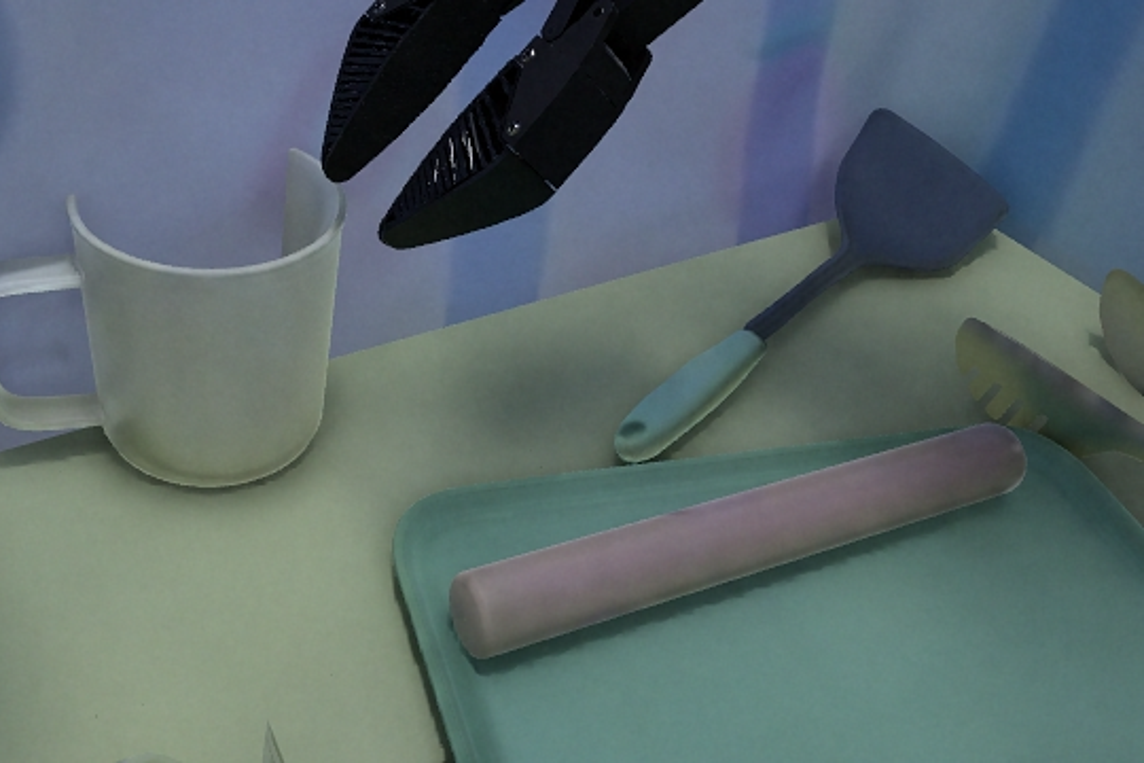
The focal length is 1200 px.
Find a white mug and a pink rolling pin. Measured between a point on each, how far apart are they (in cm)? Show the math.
White mug: pixel (255, 335), depth ≈ 42.1 cm
Pink rolling pin: pixel (653, 569), depth ≈ 42.3 cm
Gap across the image ≈ 16.2 cm
Depth gap = 42.3 − 42.1 = 0.2 cm
Straight-line distance = √(gap across the image² + depth gap²) = √(16.2² + 0.2²) = 16.2 cm
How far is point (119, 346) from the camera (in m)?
0.43
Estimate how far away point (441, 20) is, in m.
0.40
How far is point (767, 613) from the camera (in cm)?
44.8
